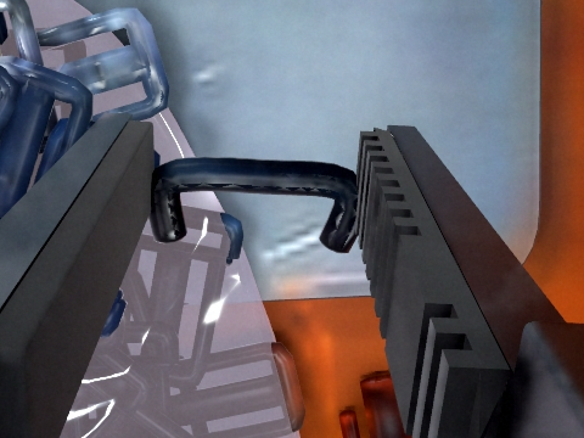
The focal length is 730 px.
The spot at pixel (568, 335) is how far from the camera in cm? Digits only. 4
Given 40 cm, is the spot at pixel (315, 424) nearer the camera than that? yes
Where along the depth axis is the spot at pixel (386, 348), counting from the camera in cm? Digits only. 7
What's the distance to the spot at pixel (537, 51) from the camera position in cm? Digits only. 16
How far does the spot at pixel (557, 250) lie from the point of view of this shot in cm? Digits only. 18
